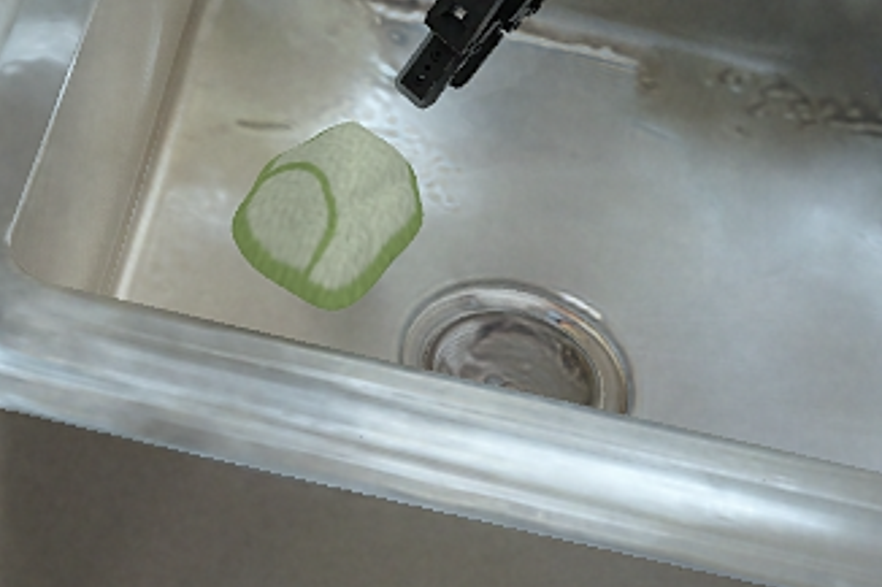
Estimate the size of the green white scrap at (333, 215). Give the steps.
Actual span: about 7.9 cm
Endpoints: (270, 161), (390, 264)
Apparent span = sqrt((390 - 270)^2 + (264 - 161)^2) = 158 px
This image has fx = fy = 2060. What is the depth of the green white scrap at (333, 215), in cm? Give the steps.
Depth = focal length * actual span / apparent span = 2060 * 7.9 / 158 = 103.0 cm
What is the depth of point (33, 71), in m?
0.721
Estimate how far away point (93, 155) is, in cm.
83.1
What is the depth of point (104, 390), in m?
0.628
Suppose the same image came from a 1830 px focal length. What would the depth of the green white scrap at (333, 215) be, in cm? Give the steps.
Depth = focal length * actual span / apparent span = 1830 * 7.9 / 158 = 91.5 cm
